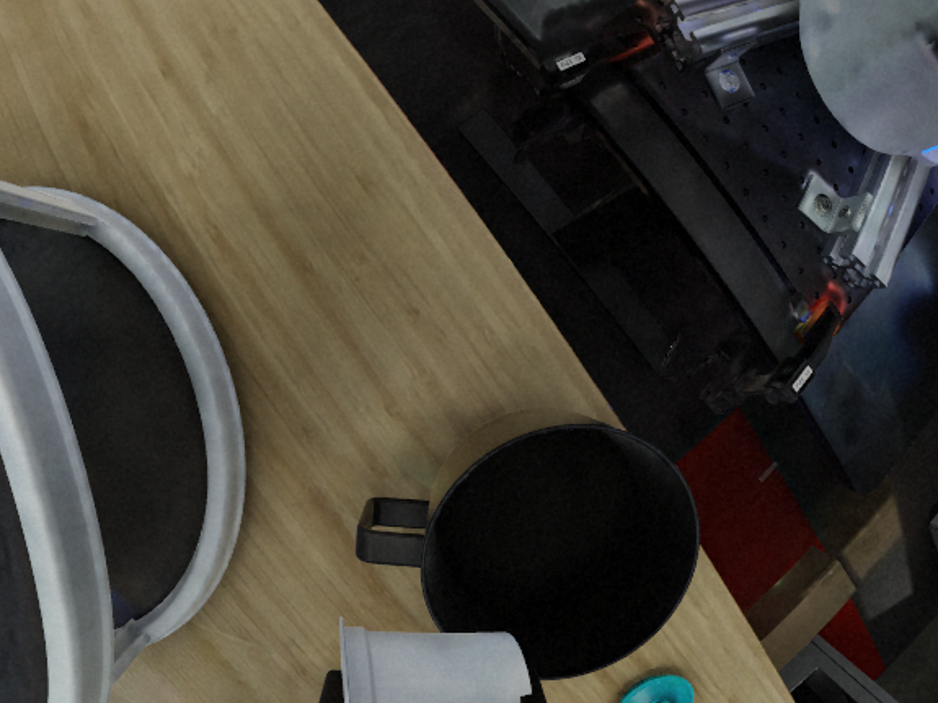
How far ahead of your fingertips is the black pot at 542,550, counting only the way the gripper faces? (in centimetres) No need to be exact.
Roughly 18 cm.
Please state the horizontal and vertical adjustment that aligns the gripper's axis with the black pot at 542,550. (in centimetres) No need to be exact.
Right: 6 cm / down: 4 cm.
